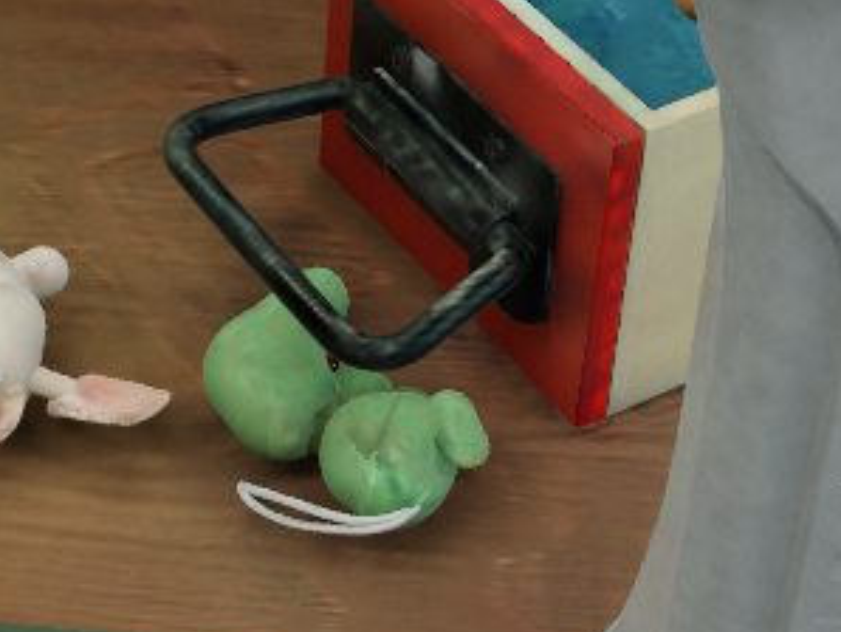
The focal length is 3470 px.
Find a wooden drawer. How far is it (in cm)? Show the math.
Position in the image: (413, 9)
Opposite edges: (225, 237), (640, 99)
Size in the image = sqrt((640 - 225)**2 + (237 - 99)**2) = 437 px
Real size ~ 10.1 cm
Depth = focal length * real size / size in the image = 3470 * 10.1 / 437 = 80.2 cm
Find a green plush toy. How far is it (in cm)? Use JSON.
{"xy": [272, 373], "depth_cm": 79.2}
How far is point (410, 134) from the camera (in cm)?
82.8
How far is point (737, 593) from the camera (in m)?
0.426
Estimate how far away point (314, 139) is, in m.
0.901
